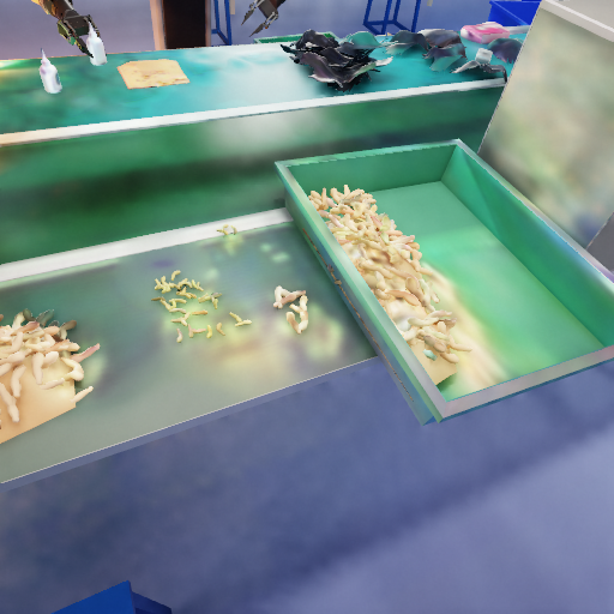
I need to know which of the surface at x=515, y=321 and the white squeeze bottle located at x=98, y=54 is farther from the camera.
the white squeeze bottle located at x=98, y=54

Please give distance of the tan card located at x=134, y=72 from the white squeeze bottle located at x=98, y=54. Report lengths in inches.
4.4in

How far away does the tan card located at x=134, y=72 sit from the point where this was shot? Report lengths in inches.
49.4in

How far does the surface at x=36, y=401 lie from the point of view of this shot? Report lengths in inches.
23.4in

which one is more distant the surface at x=517, y=386 or the surface at x=597, y=223
the surface at x=597, y=223

